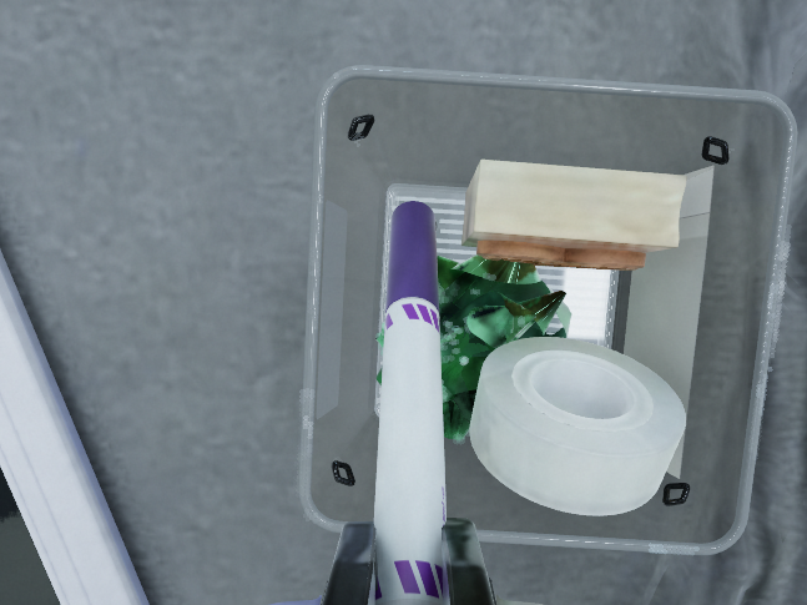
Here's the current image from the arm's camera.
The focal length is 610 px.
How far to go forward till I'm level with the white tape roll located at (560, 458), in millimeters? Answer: Something like 21 millimeters.
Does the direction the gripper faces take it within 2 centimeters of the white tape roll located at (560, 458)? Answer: Nope
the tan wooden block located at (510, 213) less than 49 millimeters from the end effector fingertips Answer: Nope
